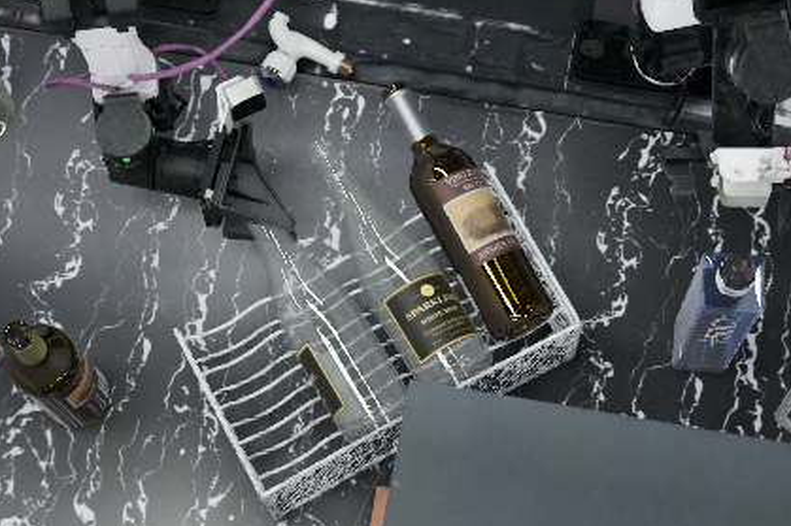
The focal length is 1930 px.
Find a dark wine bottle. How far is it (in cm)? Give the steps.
Position in the image: (448, 178)
Opposite edges: (391, 85), (528, 331)
Size in the image = sqrt((528 - 391)**2 + (331 - 85)**2) = 282 px
True size ~ 29.9 cm
Depth = focal length * true size / size in the image = 1930 * 29.9 / 282 = 204.6 cm
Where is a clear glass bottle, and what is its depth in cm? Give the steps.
Position in the image: (342, 353)
Opposite edges: (287, 341), (354, 300)
Size in the image = sqrt((354 - 287)**2 + (341 - 300)**2) = 79 px
True size ~ 8.0 cm
Depth = focal length * true size / size in the image = 1930 * 8.0 / 79 = 195.4 cm
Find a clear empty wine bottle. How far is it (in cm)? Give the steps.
Position in the image: (450, 359)
Opposite edges: (357, 280), (420, 242)
Size in the image = sqrt((420 - 357)**2 + (280 - 242)**2) = 74 px
True size ~ 7.5 cm
Depth = focal length * true size / size in the image = 1930 * 7.5 / 74 = 195.6 cm
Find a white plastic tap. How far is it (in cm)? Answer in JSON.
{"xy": [284, 59], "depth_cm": 216.0}
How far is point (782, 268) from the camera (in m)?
2.11
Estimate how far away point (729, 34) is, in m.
1.71
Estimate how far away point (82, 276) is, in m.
2.15
